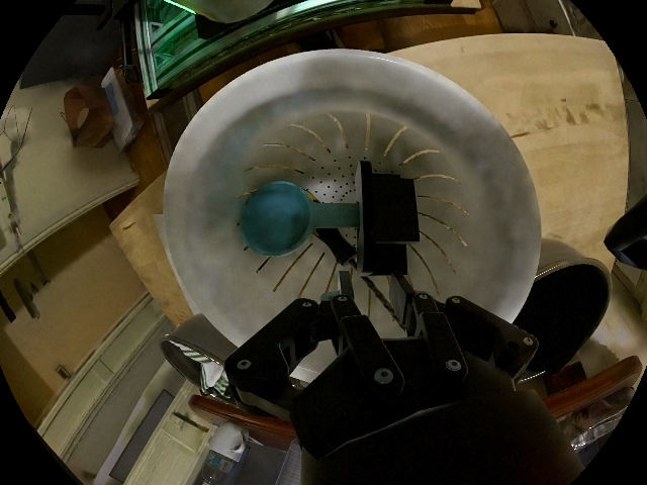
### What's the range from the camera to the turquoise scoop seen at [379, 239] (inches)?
From the lens, the turquoise scoop seen at [379, 239] is about 6.9 inches away.

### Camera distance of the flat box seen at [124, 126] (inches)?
Judging by eye, the flat box seen at [124, 126] is 45.9 inches from the camera.

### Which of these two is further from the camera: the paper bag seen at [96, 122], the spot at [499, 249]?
Between the paper bag seen at [96, 122] and the spot at [499, 249], the more distant from the lens is the paper bag seen at [96, 122].

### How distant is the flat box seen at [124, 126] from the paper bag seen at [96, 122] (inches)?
The estimated distance from the flat box seen at [124, 126] to the paper bag seen at [96, 122] is 9.5 inches.

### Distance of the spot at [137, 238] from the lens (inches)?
The distance between the lens and the spot at [137, 238] is 16.8 inches.

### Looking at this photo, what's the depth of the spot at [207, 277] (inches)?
Looking through the camera, the spot at [207, 277] is about 7.4 inches away.

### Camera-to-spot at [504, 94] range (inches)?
The camera sees the spot at [504, 94] at a depth of 6.6 inches.

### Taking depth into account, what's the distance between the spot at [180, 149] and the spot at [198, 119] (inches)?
The estimated distance from the spot at [198, 119] to the spot at [180, 149] is 0.9 inches.

